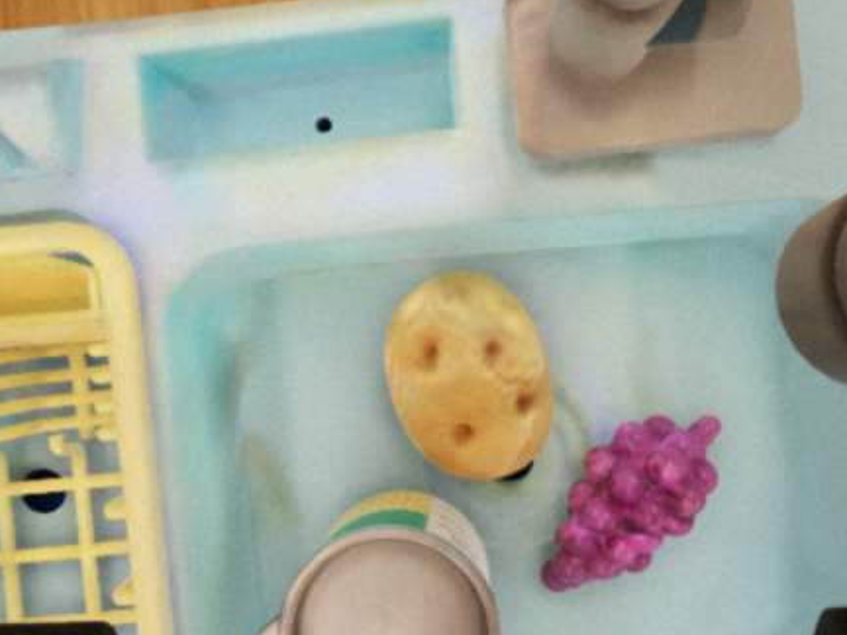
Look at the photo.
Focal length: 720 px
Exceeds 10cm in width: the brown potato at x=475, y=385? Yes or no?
no
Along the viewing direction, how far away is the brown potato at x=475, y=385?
About 22.8cm.
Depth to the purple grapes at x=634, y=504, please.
About 22.9cm.
